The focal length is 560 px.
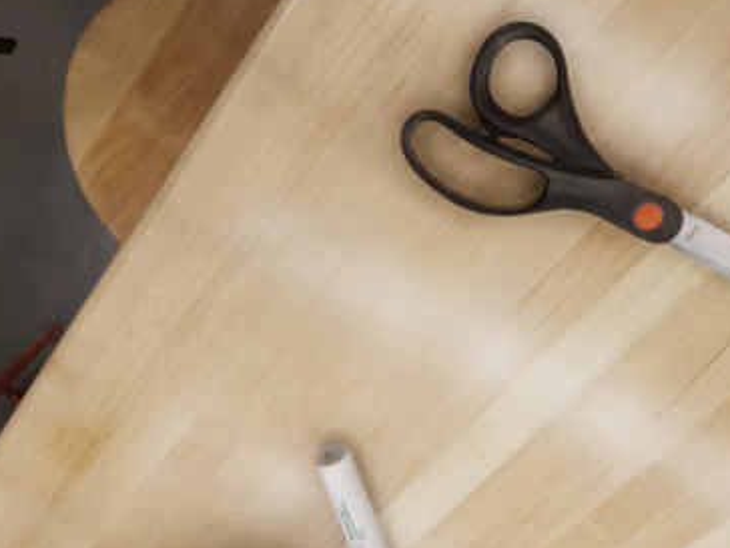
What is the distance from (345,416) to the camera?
278 mm

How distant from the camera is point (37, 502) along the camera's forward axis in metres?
0.33

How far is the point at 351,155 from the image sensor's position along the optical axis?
0.761 feet

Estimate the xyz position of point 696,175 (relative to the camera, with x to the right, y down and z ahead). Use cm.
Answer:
(13.3, -3.9, 20.8)

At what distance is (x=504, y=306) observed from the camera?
24.3 centimetres

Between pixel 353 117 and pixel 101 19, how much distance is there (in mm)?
437

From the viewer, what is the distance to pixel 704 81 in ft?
0.64

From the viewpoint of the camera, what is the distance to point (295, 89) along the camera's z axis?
22.7 cm

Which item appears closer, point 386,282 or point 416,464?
point 386,282

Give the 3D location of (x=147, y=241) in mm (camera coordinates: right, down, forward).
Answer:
(-94, -15, 263)

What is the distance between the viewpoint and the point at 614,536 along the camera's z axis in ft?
0.91

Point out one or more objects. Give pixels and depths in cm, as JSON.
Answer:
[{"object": "white marker", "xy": [370, 542], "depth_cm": 28.3}, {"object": "scissors", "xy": [572, 181], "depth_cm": 20.2}]

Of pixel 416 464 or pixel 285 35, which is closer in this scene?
pixel 285 35

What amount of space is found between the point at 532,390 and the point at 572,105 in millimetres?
130

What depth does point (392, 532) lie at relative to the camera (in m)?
0.30

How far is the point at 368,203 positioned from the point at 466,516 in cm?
17.1

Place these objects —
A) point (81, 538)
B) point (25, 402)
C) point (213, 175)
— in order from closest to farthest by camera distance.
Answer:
1. point (213, 175)
2. point (25, 402)
3. point (81, 538)
